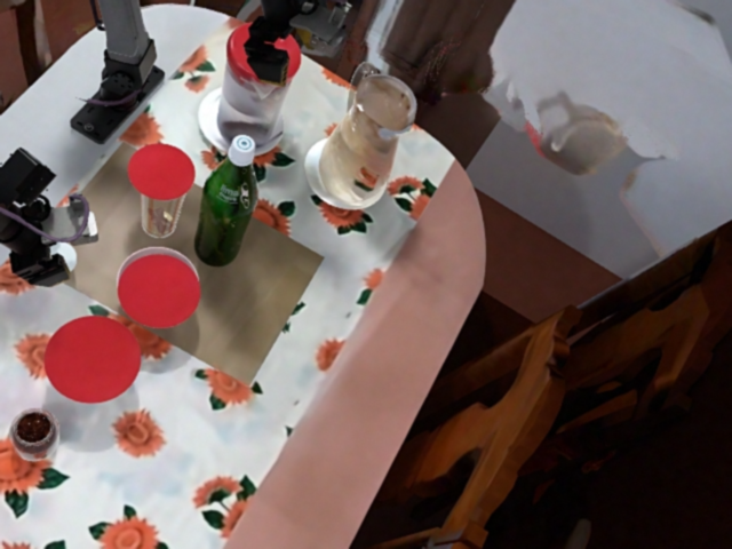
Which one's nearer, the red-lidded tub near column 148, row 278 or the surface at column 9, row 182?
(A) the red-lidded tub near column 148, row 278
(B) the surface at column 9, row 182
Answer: B
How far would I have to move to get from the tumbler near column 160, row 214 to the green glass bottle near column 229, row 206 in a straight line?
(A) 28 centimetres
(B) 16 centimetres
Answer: B
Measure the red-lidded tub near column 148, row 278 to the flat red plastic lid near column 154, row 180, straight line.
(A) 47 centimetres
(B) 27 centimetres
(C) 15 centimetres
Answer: C
